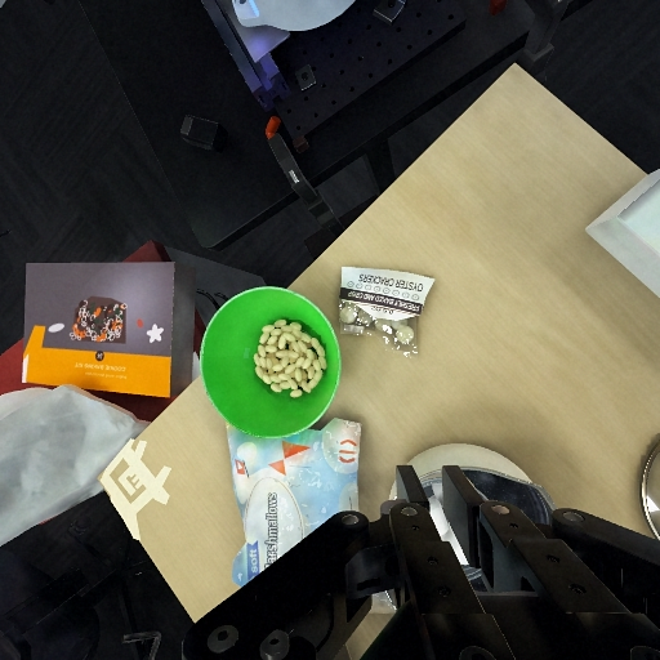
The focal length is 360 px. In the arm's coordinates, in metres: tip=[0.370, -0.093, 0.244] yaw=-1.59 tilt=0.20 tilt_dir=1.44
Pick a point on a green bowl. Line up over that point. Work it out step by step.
Green bowl: pixel (233, 331)
Where the gripper would land: (423, 389)
Gap right in the picture ≈ -0.210 m
Gap up in the picture ≈ 0.073 m
Picture right, in the arm's axes = (cos(yaw), sin(yaw)) = (cos(-1.59), sin(-1.59)) = (-0.019, -1.000)
Picture up, in the arm's axes = (-sin(yaw), cos(yaw)) = (1.000, -0.019)
Move = gap right * picture right + gap up * picture up = -0.210 * (-0.019, -1.000) + 0.073 * (1.000, -0.019) = (0.077, 0.209) m
Goal = tip + move = (0.370, -0.093) + (0.077, 0.209) = (0.447, 0.116) m
Distance to move = sqrt(0.077^2 + 0.209^2) = 0.223 m
Lined up already (within 0.02 m)? 0.223 >= 0.02, so no
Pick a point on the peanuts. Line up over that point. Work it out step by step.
Peanuts: pixel (303, 360)
Where the gripper would land: (423, 389)
Gap right in the picture ≈ -0.133 m
Gap up in the picture ≈ 0.036 m
Picture right, in the arm's axes = (cos(yaw), sin(yaw)) = (cos(-1.59), sin(-1.59)) = (-0.019, -1.000)
Picture up, in the arm's axes = (-sin(yaw), cos(yaw)) = (1.000, -0.019)
Move = gap right * picture right + gap up * picture up = -0.133 * (-0.019, -1.000) + 0.036 * (1.000, -0.019) = (0.039, 0.132) m
Goal = tip + move = (0.370, -0.093) + (0.039, 0.132) = (0.409, 0.039) m
Distance to move = sqrt(0.039^2 + 0.132^2) = 0.138 m
Lined up already (within 0.02 m)? 0.138 >= 0.02, so no
